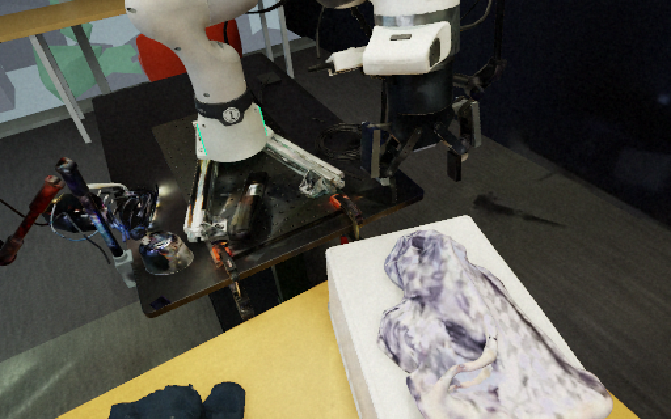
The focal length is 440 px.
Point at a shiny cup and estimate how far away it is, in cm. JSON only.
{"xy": [168, 258], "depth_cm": 80.5}
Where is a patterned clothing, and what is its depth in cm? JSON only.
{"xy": [492, 369], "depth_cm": 53.7}
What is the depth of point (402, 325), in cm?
57.3
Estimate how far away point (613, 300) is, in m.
1.658
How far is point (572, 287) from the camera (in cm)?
171.8
